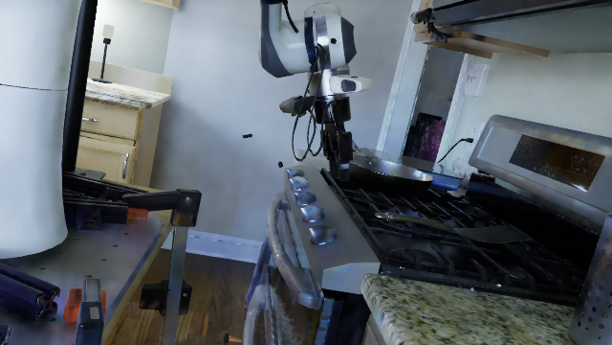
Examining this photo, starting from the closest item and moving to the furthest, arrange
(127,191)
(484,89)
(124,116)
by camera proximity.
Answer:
(127,191) < (484,89) < (124,116)

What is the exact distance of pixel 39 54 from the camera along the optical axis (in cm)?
41.0

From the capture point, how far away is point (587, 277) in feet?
2.271

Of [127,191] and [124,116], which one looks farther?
[124,116]

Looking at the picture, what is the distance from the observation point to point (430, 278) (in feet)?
2.651

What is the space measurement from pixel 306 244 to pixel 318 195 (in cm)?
26.6

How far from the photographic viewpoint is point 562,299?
33.30 inches

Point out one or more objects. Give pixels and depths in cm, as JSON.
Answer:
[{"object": "stove grate", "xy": [382, 260], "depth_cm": 82.7}, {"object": "silver frying pan", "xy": [393, 173], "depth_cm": 150.2}, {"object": "stove knob", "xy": [300, 197], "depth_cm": 112.4}]

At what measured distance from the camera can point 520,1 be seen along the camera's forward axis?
3.282 feet

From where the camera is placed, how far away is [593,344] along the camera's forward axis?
65.9 cm

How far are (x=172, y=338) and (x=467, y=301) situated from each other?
0.428m

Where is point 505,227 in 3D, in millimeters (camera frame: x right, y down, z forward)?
(441, 122, 1121)

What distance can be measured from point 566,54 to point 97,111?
1.917m

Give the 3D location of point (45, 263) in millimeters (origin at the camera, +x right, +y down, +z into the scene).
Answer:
(-228, 79, 443)

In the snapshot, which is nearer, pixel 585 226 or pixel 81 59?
pixel 81 59

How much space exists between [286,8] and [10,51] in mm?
555

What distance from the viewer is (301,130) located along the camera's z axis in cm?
305.4

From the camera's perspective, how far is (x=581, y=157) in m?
1.094
